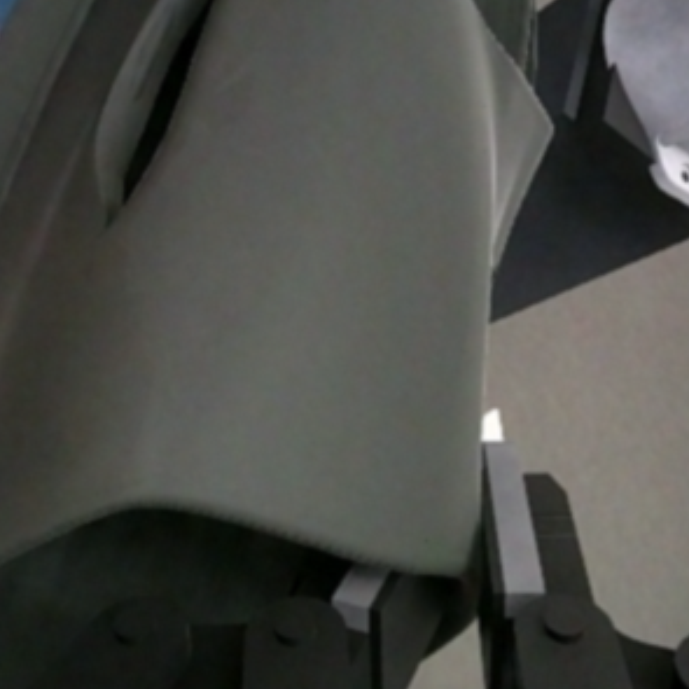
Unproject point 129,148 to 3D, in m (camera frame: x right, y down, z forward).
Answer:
(-0.028, -0.025, 0.129)

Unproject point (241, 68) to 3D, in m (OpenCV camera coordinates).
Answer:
(-0.013, -0.035, 0.123)

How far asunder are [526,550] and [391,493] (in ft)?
0.083

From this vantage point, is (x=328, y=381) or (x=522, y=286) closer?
(x=328, y=381)

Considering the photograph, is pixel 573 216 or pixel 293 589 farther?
pixel 573 216

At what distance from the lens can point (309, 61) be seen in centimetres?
12.4

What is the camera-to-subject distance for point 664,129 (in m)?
0.579

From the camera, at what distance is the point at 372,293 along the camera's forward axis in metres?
0.121

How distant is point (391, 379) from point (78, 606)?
0.073m

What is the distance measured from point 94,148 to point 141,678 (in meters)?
0.062

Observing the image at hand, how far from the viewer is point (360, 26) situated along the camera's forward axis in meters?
0.128

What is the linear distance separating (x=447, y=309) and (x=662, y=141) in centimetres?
50.1

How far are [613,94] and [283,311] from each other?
51.6 cm

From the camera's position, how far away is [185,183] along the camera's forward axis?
0.118 metres

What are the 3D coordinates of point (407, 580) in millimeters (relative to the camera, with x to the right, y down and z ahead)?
(8, 31, 133)

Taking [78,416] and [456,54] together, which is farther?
[456,54]

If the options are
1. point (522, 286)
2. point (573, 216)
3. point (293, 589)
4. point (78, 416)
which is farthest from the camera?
point (522, 286)

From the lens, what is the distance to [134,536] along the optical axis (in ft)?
0.553

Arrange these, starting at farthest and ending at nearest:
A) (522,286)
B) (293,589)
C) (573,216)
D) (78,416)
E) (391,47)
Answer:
(522,286)
(573,216)
(293,589)
(391,47)
(78,416)

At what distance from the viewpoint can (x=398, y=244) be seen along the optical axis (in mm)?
125

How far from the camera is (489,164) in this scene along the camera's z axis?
0.487 ft

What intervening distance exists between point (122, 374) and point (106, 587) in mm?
68

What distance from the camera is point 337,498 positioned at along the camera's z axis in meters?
0.114
